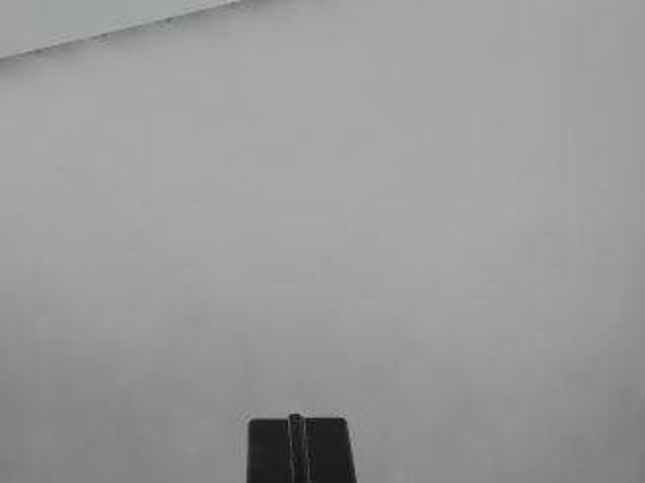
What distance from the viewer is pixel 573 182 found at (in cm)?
41.3

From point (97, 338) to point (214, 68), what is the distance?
0.234 feet

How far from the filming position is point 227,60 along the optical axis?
0.39m

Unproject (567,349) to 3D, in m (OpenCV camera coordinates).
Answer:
(0.062, 0.028, 0.413)

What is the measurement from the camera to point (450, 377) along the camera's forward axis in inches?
15.95

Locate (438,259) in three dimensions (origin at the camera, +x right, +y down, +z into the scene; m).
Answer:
(0.029, 0.004, 0.404)

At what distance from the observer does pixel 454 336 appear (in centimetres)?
40.5

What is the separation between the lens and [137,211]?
1.261ft

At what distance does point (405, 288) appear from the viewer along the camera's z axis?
0.40 meters

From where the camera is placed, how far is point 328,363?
39.7cm

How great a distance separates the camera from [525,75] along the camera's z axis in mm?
409

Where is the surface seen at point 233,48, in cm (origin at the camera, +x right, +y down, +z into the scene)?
(-2.2, -4.7, 39.0)

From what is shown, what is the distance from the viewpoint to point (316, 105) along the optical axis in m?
0.40
